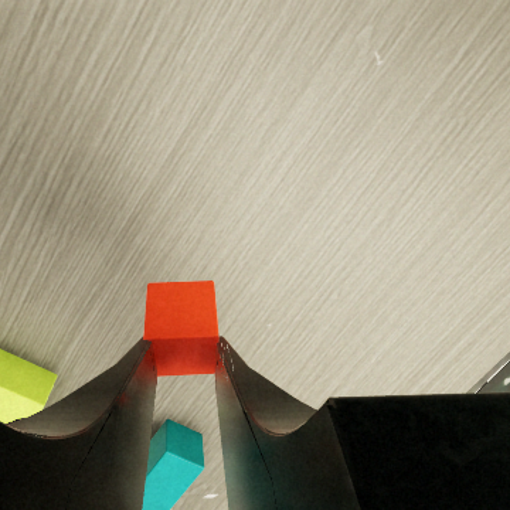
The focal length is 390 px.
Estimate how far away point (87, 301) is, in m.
0.212
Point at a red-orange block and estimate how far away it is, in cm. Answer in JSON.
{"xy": [179, 306], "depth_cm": 14.0}
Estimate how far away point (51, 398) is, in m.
0.233
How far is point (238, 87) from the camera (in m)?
0.180
